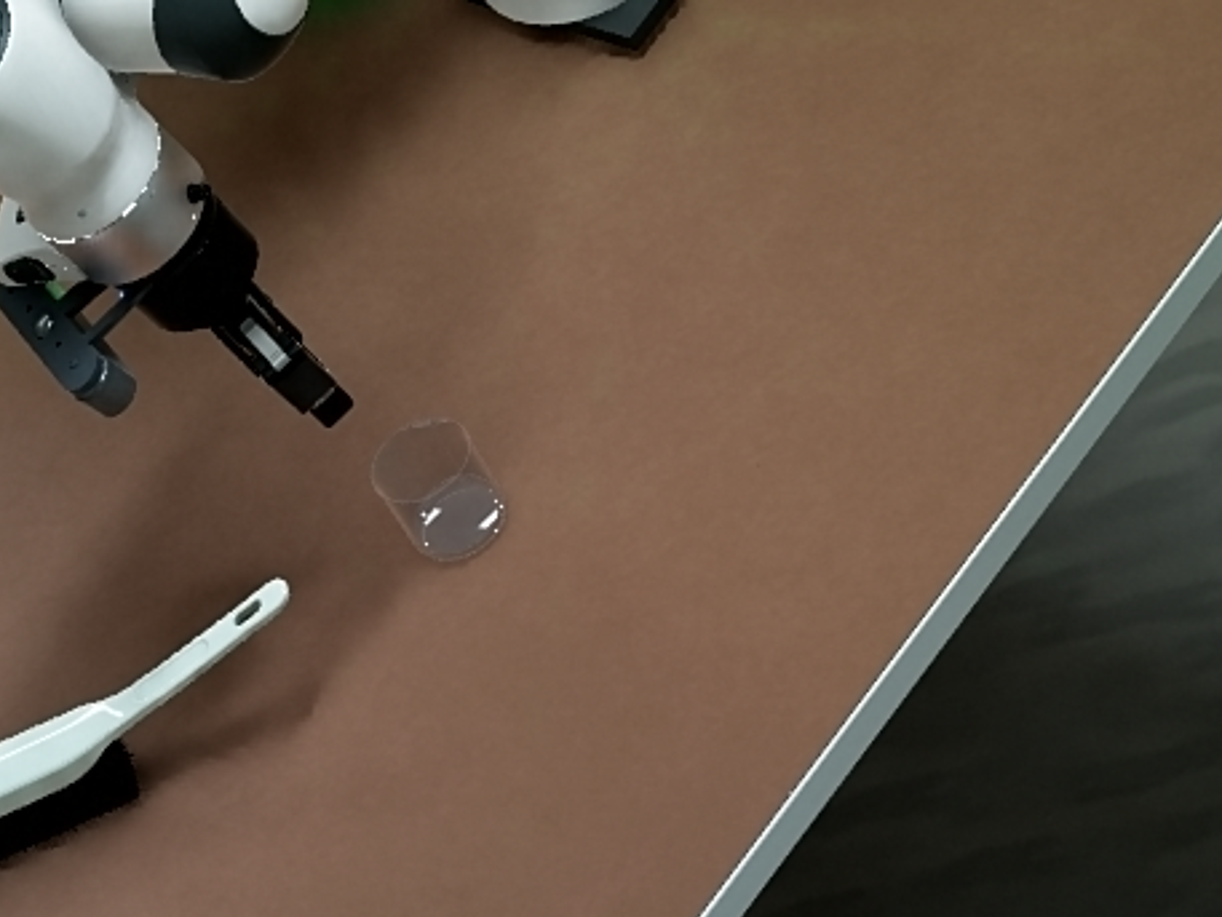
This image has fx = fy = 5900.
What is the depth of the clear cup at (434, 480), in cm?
339.5
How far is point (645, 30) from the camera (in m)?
3.590
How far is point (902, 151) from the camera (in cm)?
345.7
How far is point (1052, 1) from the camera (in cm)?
348.2
